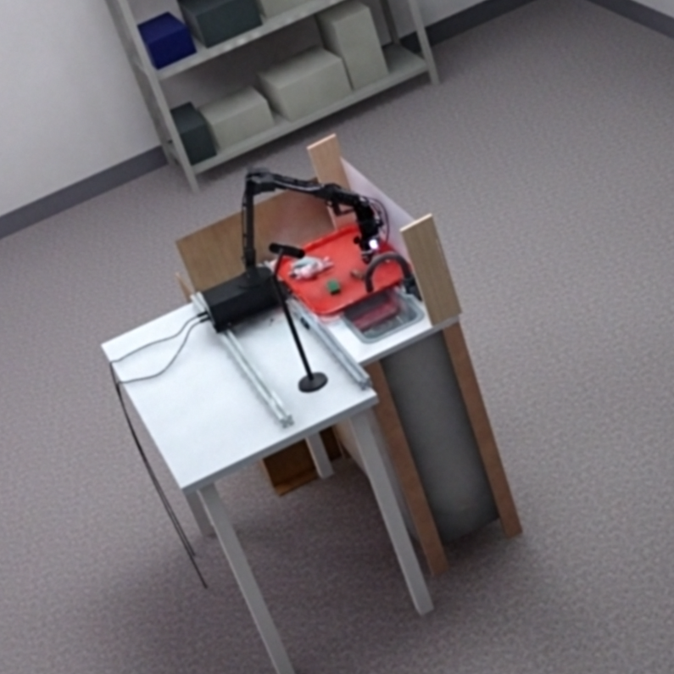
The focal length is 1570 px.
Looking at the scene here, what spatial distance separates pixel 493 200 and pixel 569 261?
2.086 ft

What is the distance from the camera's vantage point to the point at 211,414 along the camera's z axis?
157.81 inches

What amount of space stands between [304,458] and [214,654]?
79.6cm

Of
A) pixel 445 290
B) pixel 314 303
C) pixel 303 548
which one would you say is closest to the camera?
pixel 445 290

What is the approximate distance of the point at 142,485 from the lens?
5152mm

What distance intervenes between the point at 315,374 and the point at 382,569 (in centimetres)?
73.7

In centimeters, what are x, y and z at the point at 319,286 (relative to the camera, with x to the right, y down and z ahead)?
(-4.9, -14.1, 435.1)

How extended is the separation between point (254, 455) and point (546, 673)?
0.92 m

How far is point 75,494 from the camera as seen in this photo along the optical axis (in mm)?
5223

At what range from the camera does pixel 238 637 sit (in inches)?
172.35

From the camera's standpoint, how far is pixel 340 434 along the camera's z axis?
15.815ft

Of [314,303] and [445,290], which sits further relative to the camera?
[314,303]

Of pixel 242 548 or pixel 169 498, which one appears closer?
pixel 242 548

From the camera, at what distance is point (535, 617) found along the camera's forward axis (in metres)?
4.10

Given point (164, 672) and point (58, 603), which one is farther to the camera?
point (58, 603)

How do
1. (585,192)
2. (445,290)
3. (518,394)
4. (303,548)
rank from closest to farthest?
(445,290) < (303,548) < (518,394) < (585,192)

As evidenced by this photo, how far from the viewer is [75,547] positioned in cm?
497.0

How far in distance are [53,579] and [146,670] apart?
622 millimetres

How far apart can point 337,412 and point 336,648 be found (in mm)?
755

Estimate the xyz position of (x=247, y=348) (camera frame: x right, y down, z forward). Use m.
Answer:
(-0.243, 0.030, 4.237)

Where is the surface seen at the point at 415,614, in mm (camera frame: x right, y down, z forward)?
(213, 750, 4245)

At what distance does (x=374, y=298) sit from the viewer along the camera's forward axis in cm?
431.4

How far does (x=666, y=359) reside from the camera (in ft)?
16.01
